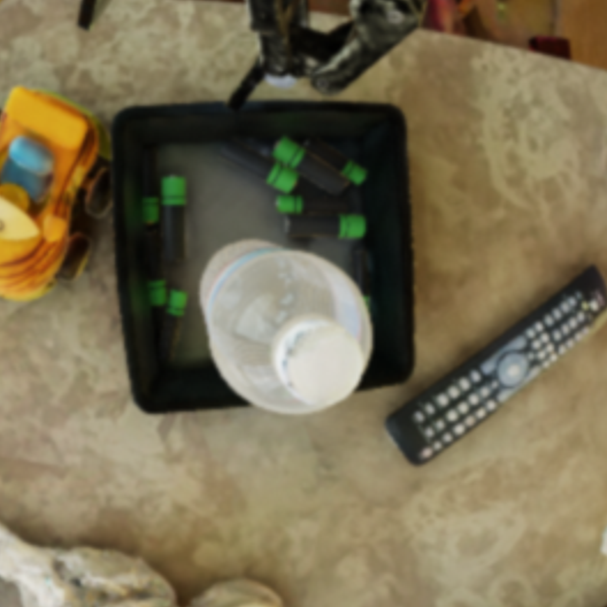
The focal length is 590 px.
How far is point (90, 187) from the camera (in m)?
0.307
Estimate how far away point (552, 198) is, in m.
0.443
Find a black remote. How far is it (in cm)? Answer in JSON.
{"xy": [502, 371], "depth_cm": 40.7}
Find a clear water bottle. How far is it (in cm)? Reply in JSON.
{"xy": [258, 283], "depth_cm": 20.5}
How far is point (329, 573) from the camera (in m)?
0.400
